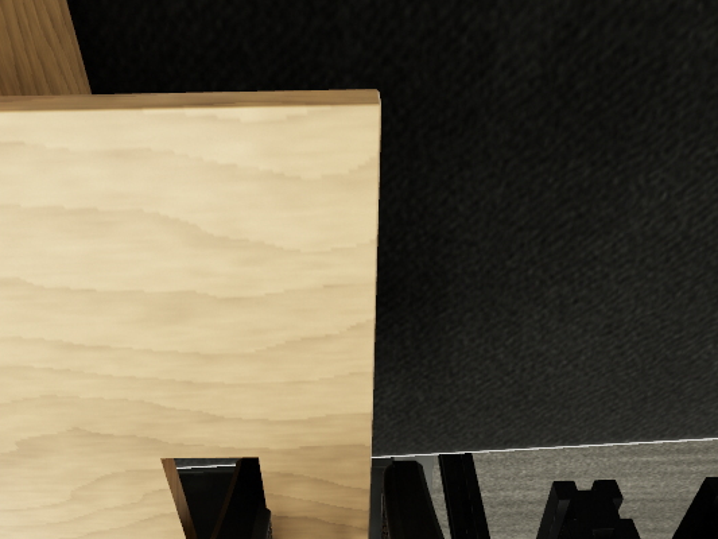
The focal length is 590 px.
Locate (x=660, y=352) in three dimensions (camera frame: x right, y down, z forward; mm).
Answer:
(101, 28, 204)

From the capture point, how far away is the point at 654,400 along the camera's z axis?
21.9 cm

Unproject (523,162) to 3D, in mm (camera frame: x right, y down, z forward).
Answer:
(43, -28, 158)

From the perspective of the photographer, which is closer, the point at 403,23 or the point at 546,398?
the point at 403,23

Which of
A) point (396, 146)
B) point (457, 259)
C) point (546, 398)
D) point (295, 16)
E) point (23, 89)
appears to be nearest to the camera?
point (23, 89)

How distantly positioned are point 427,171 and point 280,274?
102 mm

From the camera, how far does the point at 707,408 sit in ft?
0.73

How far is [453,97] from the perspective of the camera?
146 millimetres

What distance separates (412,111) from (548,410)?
0.13 meters

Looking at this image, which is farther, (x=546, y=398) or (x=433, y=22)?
(x=546, y=398)

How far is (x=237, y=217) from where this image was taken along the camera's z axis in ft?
0.20

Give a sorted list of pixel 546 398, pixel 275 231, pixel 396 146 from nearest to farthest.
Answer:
1. pixel 275 231
2. pixel 396 146
3. pixel 546 398

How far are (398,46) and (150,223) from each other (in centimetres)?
9.7

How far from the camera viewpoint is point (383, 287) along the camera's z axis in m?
0.18

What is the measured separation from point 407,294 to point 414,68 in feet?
0.23

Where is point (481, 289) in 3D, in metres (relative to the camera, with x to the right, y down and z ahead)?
(0.038, 0.006, 0.184)

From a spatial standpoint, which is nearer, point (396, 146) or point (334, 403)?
point (334, 403)

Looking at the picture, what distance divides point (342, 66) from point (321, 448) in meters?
0.09

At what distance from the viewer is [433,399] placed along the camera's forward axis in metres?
0.21

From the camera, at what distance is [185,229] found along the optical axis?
60mm

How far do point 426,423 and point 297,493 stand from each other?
140 millimetres

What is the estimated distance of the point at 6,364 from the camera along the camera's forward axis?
0.07m

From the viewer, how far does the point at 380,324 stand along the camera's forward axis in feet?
0.63
